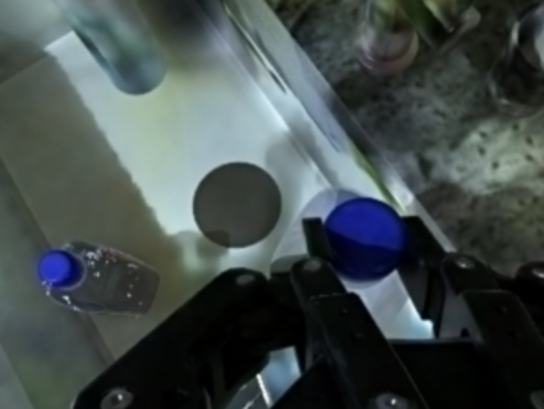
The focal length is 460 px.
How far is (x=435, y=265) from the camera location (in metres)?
0.132

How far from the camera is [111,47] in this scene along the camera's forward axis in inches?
7.23

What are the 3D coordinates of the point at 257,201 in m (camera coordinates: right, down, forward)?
(-0.017, 0.000, 0.567)

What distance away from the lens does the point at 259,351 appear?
121mm

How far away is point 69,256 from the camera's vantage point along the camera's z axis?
0.380m

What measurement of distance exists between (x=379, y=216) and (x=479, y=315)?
0.217 feet

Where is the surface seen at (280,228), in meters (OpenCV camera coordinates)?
(0.011, 0.033, 0.555)

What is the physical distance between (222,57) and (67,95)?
210 millimetres

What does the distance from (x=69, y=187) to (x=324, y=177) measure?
321mm

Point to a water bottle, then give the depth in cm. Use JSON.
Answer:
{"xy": [111, 279], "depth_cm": 41.8}

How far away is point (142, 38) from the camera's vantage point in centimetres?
19.1

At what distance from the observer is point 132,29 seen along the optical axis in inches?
7.22

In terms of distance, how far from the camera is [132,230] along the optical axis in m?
0.570

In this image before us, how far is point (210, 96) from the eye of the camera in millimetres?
614
